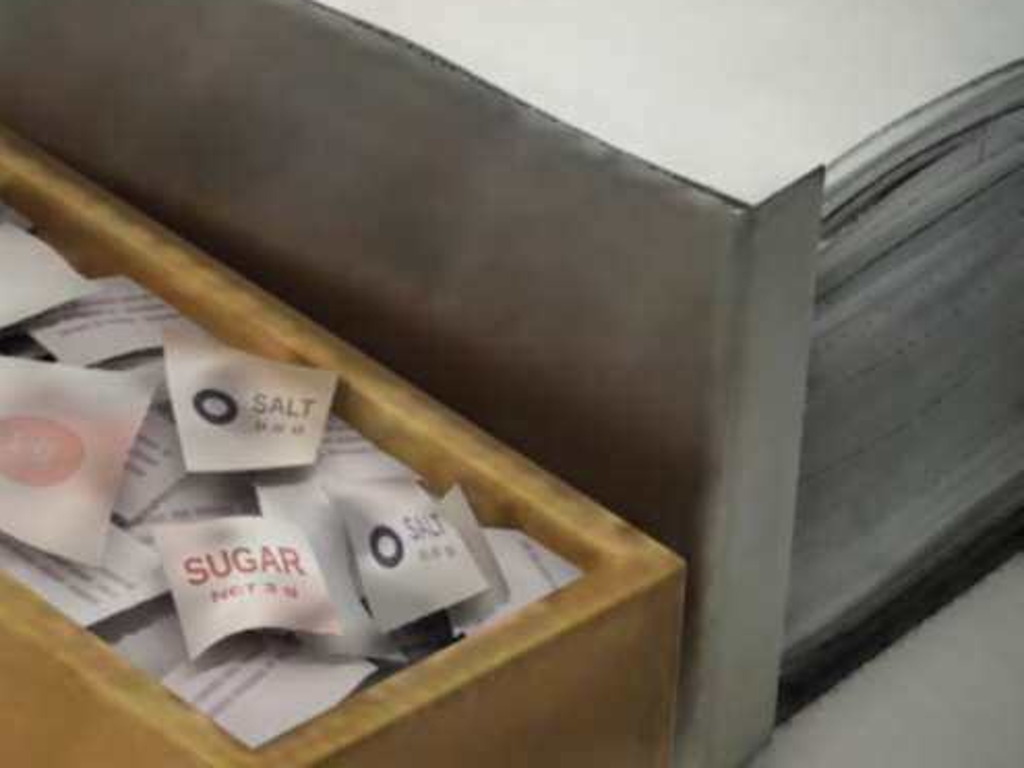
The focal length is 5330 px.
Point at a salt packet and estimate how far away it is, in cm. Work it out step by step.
Location: (269, 423)
Edge pixels: (169, 396), (320, 436)
Span in pixels = √((320 − 169)² + (436 − 396)²) = 156 px
Real span ≈ 2.6 cm
Distance from the camera = focal length × real span / span in pixels = 5330 × 2.6 / 156 = 88.8 cm
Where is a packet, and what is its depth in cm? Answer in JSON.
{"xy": [46, 435], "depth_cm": 83.0}
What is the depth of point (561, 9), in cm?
86.1
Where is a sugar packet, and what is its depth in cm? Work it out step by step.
Location: (238, 588)
Edge pixels: (172, 594), (320, 569)
Span in pixels = √((320 − 172)² + (594 − 569)²) = 150 px
Real span ≈ 2.3 cm
Distance from the camera = focal length × real span / span in pixels = 5330 × 2.3 / 150 = 81.7 cm
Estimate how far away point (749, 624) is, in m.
0.85
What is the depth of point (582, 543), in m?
0.82
